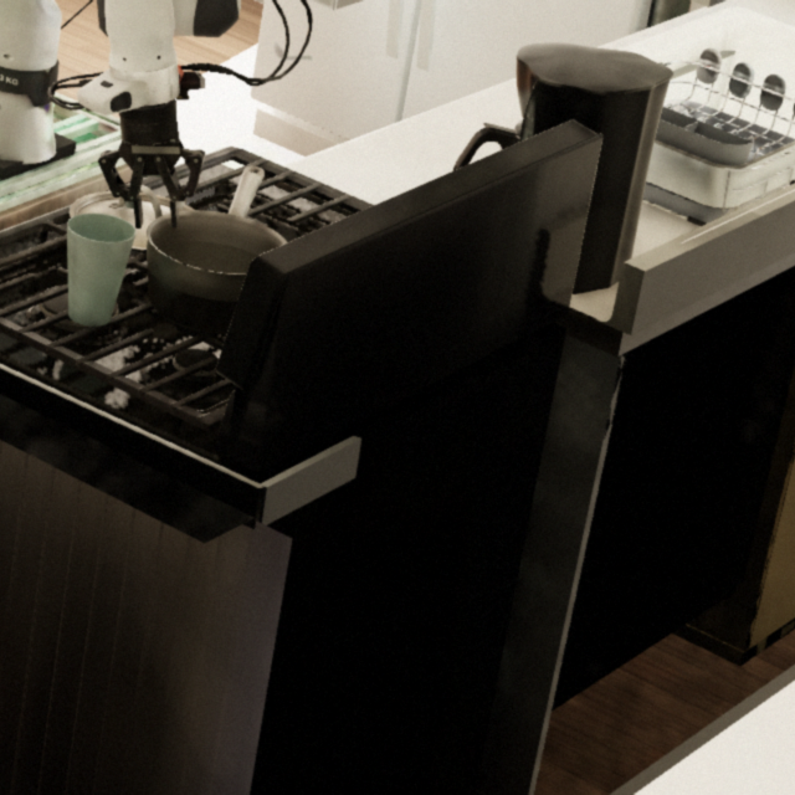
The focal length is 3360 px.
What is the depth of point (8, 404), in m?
4.202
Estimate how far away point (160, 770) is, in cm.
426.2
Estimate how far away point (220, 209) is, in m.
4.774
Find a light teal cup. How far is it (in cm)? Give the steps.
Location: (102, 276)
Endpoints: (101, 213), (101, 325)
Apparent size = 325 - 213 = 112 px
Real size ≈ 14.5 cm
Distance from the camera = focal length · real size / apparent size = 3360 · 14.5 / 112 = 435.0 cm
